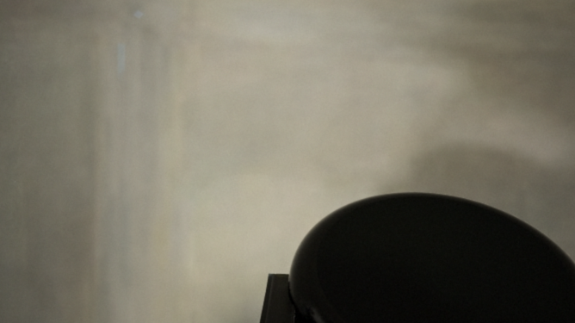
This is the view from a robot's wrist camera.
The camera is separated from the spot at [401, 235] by 0.155 m.
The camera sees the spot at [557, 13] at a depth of 0.277 m.
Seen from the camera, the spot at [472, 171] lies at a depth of 0.314 m.
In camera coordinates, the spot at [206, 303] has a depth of 0.373 m.
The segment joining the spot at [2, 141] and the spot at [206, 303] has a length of 0.157 m.
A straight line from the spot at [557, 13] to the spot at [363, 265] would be 0.189 m long.
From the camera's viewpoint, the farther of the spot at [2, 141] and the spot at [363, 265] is the spot at [2, 141].
